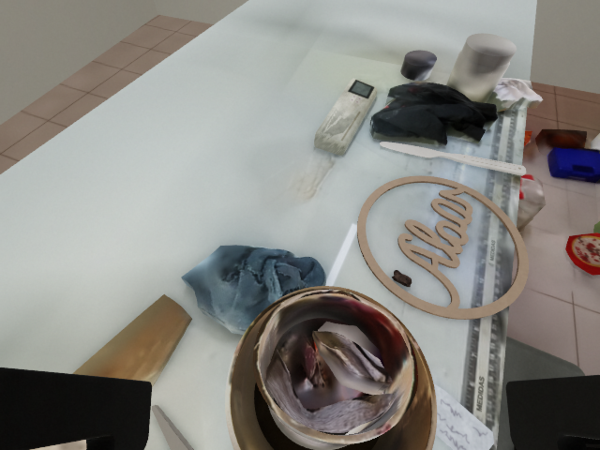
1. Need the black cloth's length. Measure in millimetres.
162 mm.
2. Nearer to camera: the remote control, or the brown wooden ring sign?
The brown wooden ring sign.
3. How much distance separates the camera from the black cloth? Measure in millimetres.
421 mm.
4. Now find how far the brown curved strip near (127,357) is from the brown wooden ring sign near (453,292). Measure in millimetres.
307 mm.
